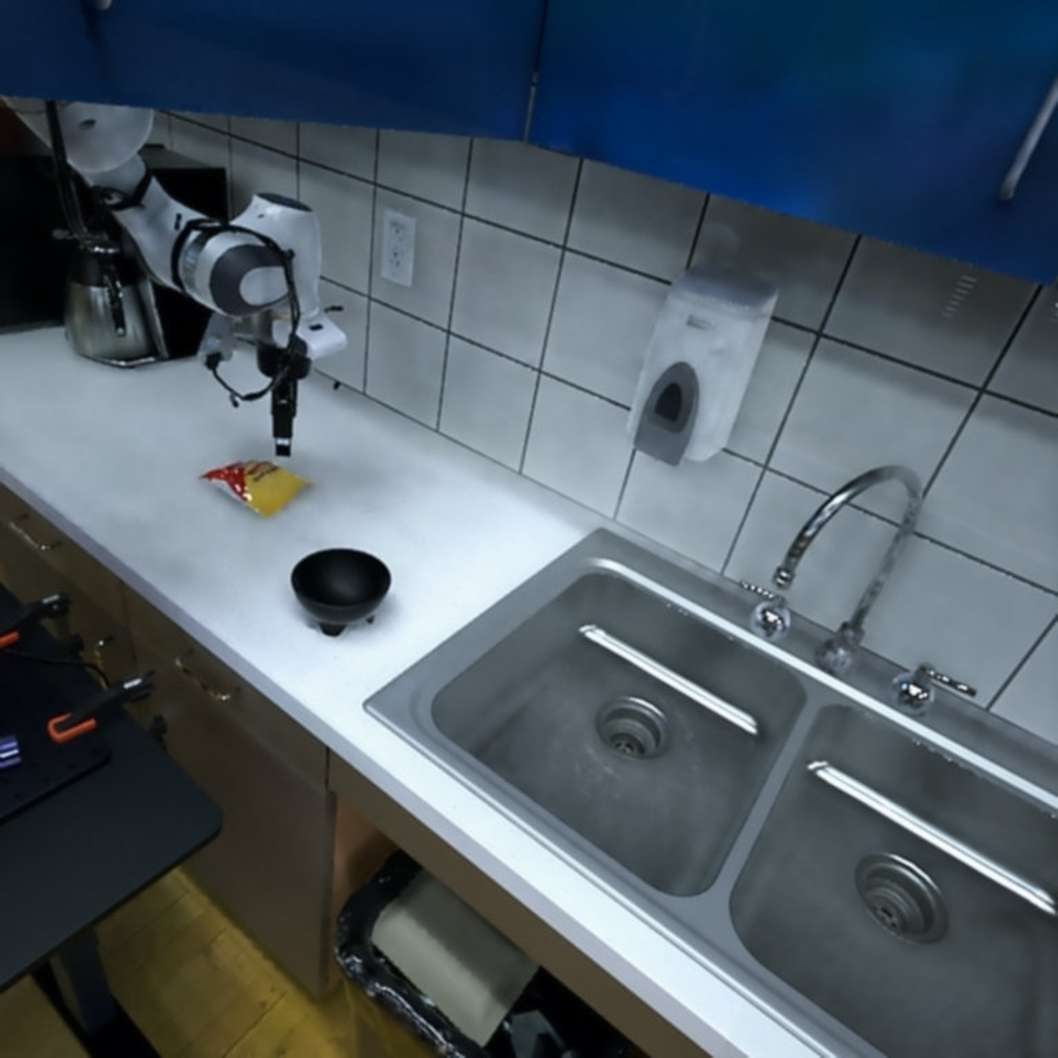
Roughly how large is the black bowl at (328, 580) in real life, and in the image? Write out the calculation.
Physical size ~ 12.0 cm
Edge pixels: (299, 604), (389, 570)
Size in pixels = sqrt((389 - 299)**2 + (604 - 570)**2) = 96 px
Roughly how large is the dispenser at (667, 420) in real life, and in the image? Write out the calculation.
Physical size ~ 13.9 cm
Edge pixels: (654, 457), (688, 363)
Size in pixels = sqrt((688 - 654)**2 + (457 - 363)**2) = 100 px
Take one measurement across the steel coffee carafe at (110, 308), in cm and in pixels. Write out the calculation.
Physical size ~ 19.3 cm
Edge pixels: (110, 253), (110, 357)
Size in pixels = 357 - 253 = 104 px
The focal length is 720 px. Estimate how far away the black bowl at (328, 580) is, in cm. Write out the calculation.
Depth = focal length * physical size / size in pixels = 720 * 12.0 / 96 = 90.0 cm
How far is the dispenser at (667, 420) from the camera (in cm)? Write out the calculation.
Depth = focal length * physical size / size in pixels = 720 * 13.9 / 100 = 100.1 cm
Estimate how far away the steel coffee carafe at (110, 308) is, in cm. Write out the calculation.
Depth = focal length * physical size / size in pixels = 720 * 19.3 / 104 = 133.6 cm
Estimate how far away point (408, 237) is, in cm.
125.7
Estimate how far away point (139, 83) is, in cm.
43.1
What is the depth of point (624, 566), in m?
1.124
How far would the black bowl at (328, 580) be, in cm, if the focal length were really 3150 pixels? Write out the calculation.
Depth = focal length * physical size / size in pixels = 3150 * 12.0 / 96 = 393.8 cm
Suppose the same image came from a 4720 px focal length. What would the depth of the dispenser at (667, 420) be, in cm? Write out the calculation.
Depth = focal length * physical size / size in pixels = 4720 * 13.9 / 100 = 656.1 cm
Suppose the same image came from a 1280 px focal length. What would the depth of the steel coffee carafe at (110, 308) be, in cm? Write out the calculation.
Depth = focal length * physical size / size in pixels = 1280 * 19.3 / 104 = 237.5 cm
